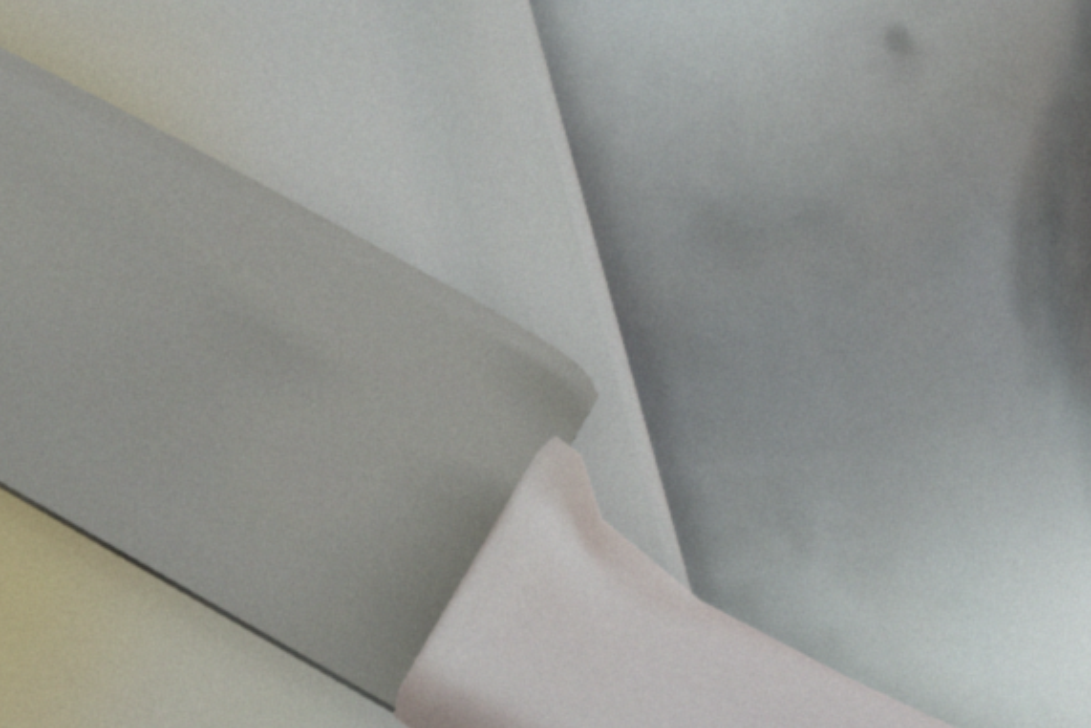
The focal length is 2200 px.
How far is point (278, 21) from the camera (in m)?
0.296
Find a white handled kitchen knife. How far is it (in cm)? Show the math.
Pixel: (146, 373)
Endpoints: (328, 676), (530, 332)
Apparent size = √((530 - 328)² + (676 - 332)²) = 399 px
Actual size ≈ 5.1 cm
Depth = focal length · actual size / apparent size = 2200 · 5.1 / 399 = 28.1 cm
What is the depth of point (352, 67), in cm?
29.5
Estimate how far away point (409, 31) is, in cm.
29.9
